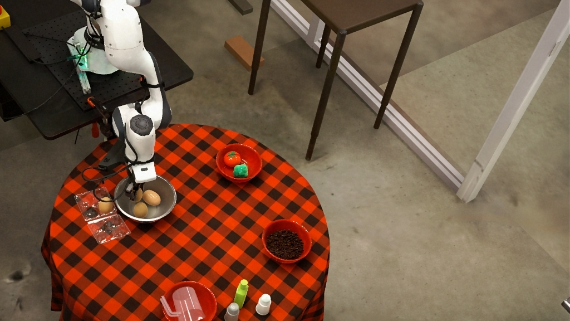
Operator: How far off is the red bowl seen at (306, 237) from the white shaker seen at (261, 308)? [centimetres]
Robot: 31
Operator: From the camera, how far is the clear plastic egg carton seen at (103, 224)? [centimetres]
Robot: 257
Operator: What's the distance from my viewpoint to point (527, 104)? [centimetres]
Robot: 345
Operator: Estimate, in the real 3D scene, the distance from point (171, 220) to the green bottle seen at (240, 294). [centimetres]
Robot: 39
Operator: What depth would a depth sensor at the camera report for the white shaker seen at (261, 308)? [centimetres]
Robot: 246
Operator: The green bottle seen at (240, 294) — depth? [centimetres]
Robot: 243
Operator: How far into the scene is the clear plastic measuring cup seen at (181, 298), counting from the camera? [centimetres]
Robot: 239
